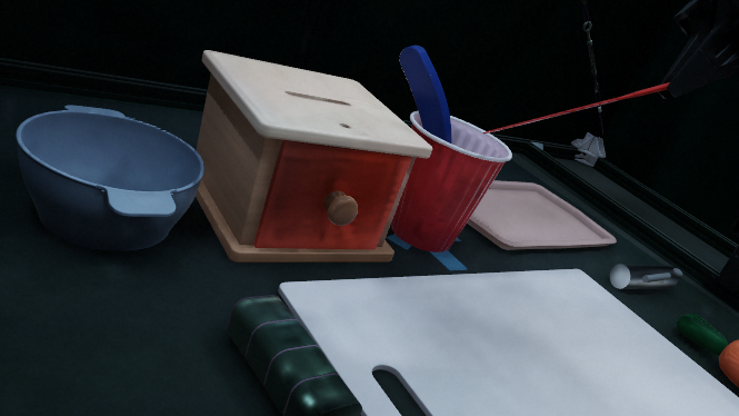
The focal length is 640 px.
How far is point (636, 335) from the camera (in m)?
0.609
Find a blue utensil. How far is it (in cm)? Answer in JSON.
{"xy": [423, 97], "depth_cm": 59.2}
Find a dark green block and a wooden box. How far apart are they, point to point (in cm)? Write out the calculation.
Dark green block: at (307, 387), depth ≈ 34.6 cm
Wooden box: at (258, 132), depth ≈ 43.6 cm
Offset in the image plane ≈ 16.3 cm
Depth offset = 43.6 - 34.6 = 9.0 cm
Straight-line distance = √(offset in the image plane² + depth offset²) = √(16.3² + 9.0²) = 18.6 cm
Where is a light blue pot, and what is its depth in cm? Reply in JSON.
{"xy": [105, 187], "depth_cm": 39.5}
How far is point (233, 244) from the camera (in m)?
0.483
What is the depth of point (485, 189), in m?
0.594
